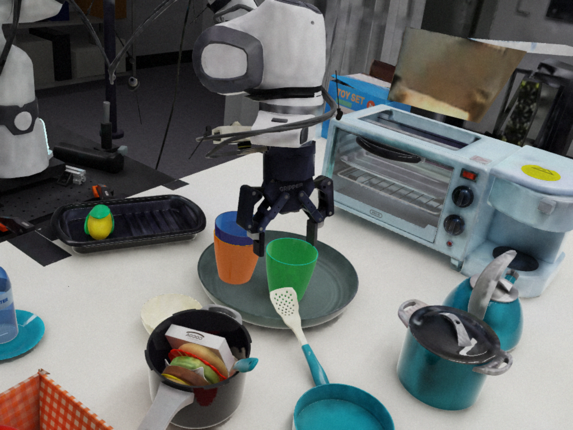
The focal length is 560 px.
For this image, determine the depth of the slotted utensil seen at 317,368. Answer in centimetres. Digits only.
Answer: 70.4
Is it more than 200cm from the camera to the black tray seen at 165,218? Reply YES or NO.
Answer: NO
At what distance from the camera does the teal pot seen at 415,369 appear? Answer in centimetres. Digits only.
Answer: 68.9
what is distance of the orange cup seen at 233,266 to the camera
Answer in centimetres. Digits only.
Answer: 84.0
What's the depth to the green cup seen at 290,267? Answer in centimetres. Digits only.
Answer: 79.1
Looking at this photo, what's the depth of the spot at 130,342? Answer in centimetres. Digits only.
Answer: 73.3
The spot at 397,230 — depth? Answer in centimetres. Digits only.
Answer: 104.2
